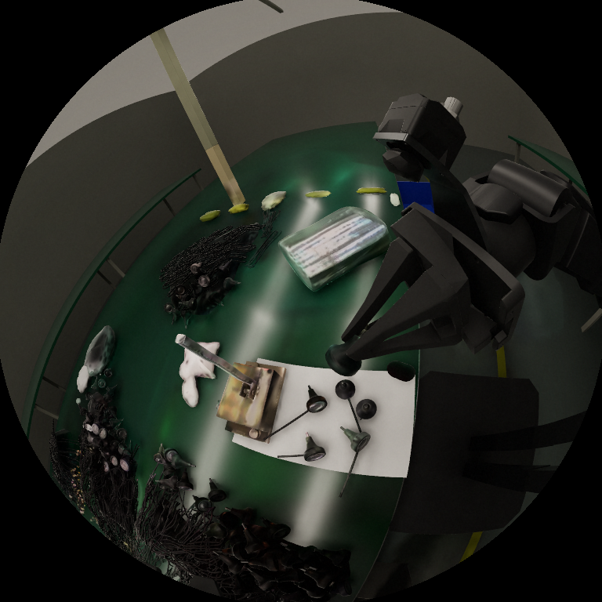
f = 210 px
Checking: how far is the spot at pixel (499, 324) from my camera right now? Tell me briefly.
About 8.5 cm.

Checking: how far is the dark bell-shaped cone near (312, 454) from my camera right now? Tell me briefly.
About 19.5 cm.

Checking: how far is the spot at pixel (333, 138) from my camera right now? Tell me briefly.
About 118.3 cm.

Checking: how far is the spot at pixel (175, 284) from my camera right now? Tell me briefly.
About 51.2 cm.

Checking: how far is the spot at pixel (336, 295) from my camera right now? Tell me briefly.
About 35.6 cm.

